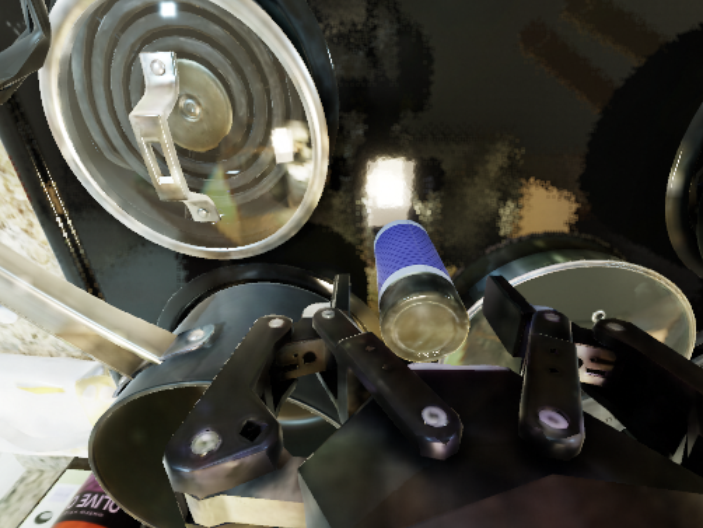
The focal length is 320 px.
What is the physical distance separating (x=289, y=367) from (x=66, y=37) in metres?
0.221

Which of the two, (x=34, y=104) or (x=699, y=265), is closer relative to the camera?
(x=34, y=104)

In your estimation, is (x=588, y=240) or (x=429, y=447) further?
(x=588, y=240)

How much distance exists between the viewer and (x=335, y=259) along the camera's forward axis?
26.4cm

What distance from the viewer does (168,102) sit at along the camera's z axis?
0.171m

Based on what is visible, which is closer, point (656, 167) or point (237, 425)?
point (237, 425)

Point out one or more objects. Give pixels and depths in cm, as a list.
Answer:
- small jar [406, 251]: 19.2 cm

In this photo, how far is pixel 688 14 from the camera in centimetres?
18.6

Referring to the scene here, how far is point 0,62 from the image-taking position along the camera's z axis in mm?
83

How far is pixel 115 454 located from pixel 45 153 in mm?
217

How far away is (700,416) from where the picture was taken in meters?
0.075

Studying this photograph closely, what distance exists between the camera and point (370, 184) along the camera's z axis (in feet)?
0.773

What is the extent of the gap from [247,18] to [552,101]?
0.629 feet

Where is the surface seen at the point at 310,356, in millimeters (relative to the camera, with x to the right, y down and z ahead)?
(-15, 34, 116)

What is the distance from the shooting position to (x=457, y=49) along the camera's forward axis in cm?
19.7

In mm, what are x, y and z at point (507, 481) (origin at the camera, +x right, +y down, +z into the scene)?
(30, 42, 62)

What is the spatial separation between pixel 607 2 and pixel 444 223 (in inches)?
6.11

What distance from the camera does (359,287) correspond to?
0.905ft
